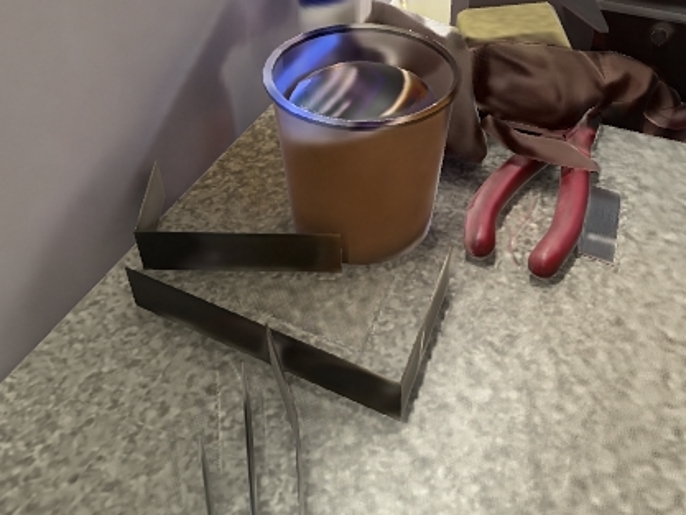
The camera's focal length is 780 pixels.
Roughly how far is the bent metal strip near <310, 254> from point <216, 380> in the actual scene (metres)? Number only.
0.072
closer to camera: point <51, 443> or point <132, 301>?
point <51, 443>
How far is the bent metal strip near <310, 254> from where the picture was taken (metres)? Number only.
0.364
